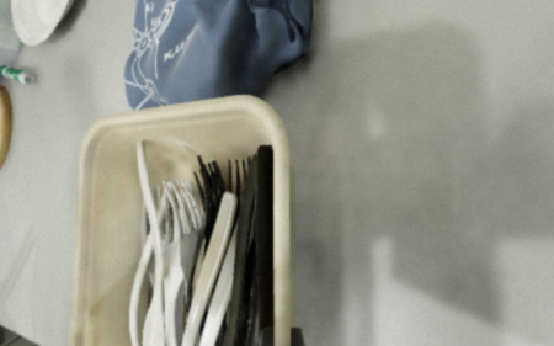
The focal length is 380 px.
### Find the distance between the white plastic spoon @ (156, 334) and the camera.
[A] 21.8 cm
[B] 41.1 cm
A

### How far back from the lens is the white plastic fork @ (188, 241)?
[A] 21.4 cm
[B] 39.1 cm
A

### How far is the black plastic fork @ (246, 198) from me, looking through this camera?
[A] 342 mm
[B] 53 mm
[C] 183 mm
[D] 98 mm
C

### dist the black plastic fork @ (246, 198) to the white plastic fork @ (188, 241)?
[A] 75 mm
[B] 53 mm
B

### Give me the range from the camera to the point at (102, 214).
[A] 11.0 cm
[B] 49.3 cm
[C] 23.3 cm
C

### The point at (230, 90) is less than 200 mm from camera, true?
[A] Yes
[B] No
B

